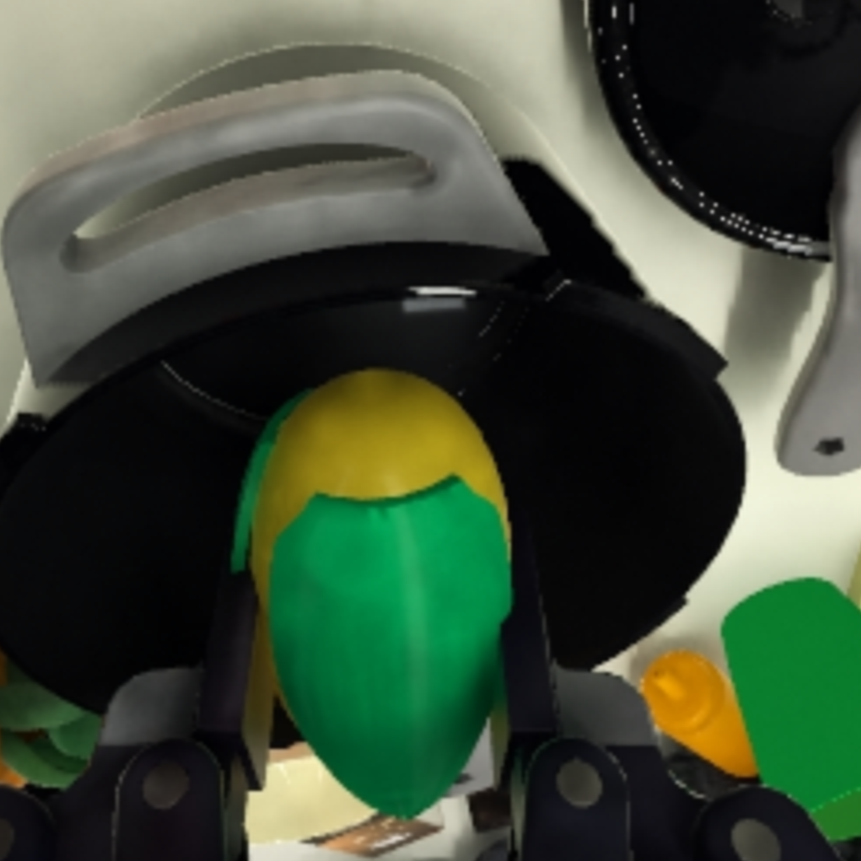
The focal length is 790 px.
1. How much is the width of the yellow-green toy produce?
about 3.4 cm
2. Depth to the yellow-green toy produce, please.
about 9.5 cm
